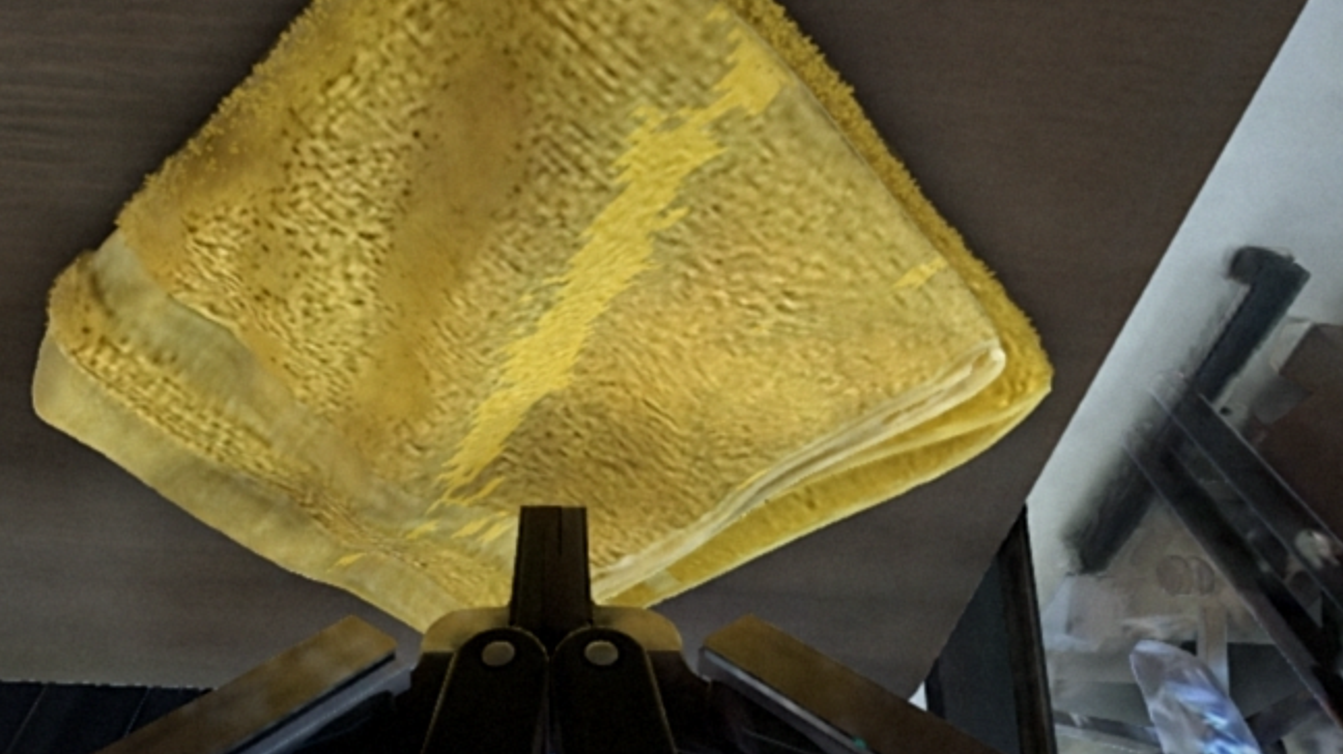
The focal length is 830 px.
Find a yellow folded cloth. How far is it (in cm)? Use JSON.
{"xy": [473, 210], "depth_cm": 14.4}
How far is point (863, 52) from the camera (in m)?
0.162
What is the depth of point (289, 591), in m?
0.260
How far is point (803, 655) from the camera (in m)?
0.097
